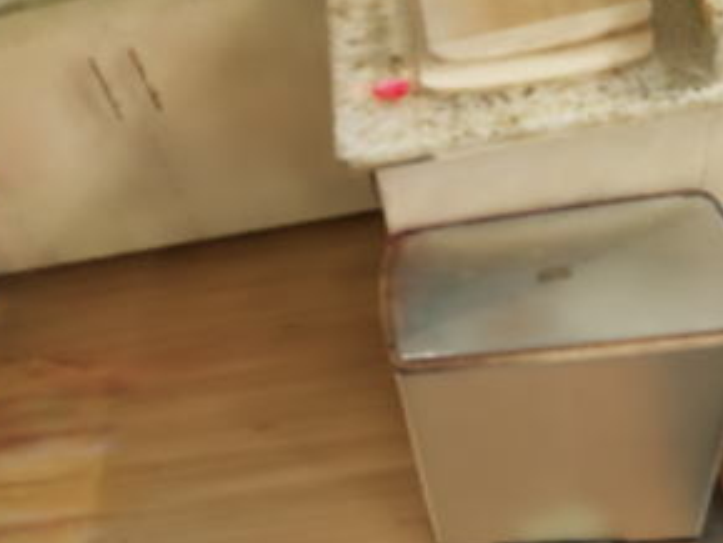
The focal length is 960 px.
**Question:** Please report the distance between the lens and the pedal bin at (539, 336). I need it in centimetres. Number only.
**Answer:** 133

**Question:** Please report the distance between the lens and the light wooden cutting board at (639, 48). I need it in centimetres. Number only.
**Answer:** 134

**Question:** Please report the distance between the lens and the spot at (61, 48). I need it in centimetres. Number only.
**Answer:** 189

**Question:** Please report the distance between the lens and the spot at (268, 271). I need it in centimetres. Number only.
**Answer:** 237

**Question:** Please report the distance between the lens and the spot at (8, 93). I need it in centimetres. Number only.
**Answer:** 196

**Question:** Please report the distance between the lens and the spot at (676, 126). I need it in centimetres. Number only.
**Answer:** 137

